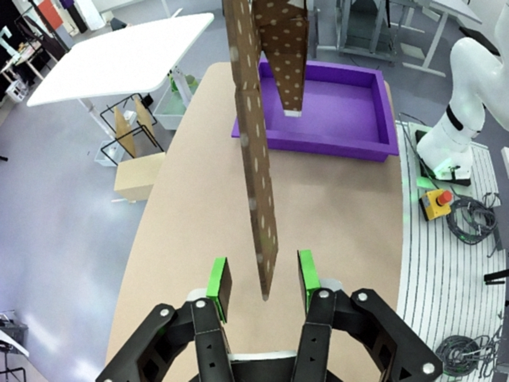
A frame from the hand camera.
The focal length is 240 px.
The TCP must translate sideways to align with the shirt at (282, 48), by 34 mm right.
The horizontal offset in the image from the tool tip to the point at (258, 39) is 5 mm left.
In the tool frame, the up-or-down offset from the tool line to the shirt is 197 mm up.
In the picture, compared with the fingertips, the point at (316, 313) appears lower.
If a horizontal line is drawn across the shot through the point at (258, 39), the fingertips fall below it.
